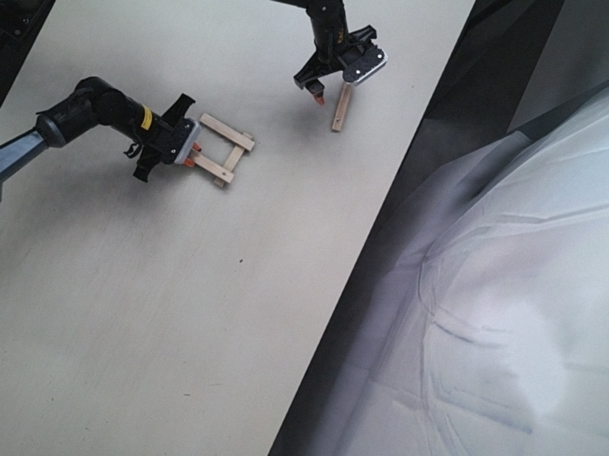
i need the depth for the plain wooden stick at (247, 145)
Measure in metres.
1.34 m.
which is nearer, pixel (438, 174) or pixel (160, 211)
Pixel (160, 211).
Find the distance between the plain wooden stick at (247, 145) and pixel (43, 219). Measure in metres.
0.39 m.
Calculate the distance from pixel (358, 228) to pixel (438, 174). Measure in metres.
0.73 m.
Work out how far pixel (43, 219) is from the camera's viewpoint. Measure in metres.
1.30 m.
